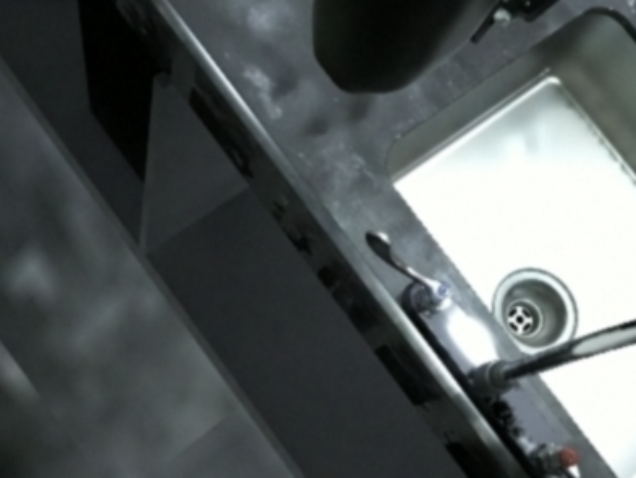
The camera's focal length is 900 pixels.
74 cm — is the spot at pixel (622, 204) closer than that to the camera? Nope.
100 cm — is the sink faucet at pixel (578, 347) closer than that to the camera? Yep.
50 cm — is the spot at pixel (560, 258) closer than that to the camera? Nope.
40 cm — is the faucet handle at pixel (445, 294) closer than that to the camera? Nope.
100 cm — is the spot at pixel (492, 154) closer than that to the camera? Nope.
